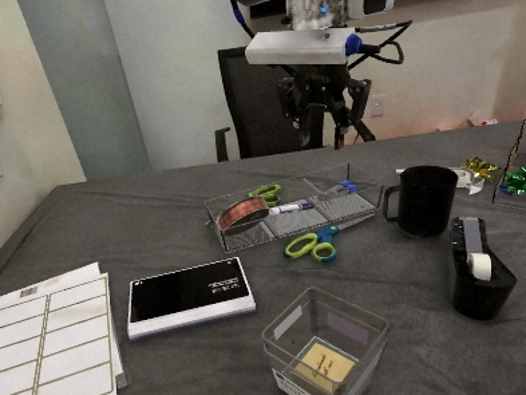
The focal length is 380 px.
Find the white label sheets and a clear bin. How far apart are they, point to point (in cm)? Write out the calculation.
White label sheets: pixel (18, 371), depth: about 53.7 cm
Clear bin: pixel (328, 316), depth: about 45.1 cm
Gap across the image: about 43.0 cm
Depth gap = 53.7 - 45.1 = 8.6 cm
Distance = sqrt(gap across the image^2 + depth gap^2) = sqrt(43.0^2 + 8.6^2) = 43.9 cm
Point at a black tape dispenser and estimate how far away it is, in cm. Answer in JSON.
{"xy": [486, 295], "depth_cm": 45.8}
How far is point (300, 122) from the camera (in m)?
0.61
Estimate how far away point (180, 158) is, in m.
2.35
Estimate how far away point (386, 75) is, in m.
2.04
